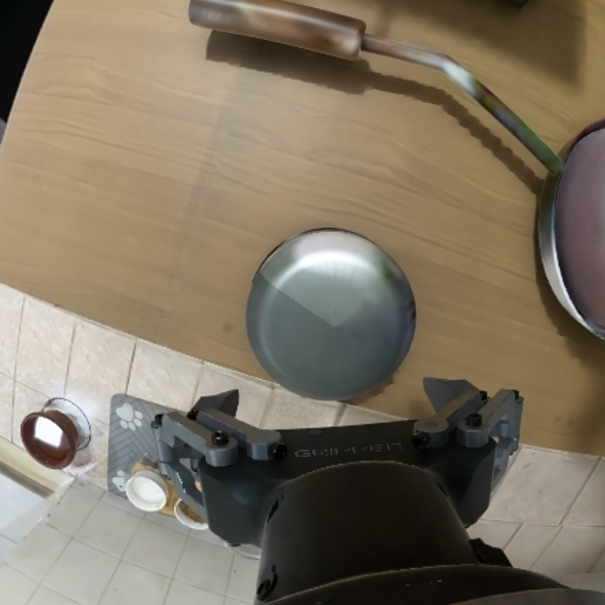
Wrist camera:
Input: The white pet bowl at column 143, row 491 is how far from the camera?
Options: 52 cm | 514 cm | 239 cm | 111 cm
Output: 111 cm
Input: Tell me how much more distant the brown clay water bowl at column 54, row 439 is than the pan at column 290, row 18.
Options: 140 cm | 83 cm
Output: 83 cm
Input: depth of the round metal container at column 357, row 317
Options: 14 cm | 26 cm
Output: 26 cm
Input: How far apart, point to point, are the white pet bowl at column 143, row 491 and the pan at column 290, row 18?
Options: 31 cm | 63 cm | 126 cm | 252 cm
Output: 126 cm
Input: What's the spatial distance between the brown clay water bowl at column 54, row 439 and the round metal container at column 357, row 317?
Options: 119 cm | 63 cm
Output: 119 cm
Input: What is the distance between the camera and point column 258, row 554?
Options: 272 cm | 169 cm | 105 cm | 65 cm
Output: 105 cm
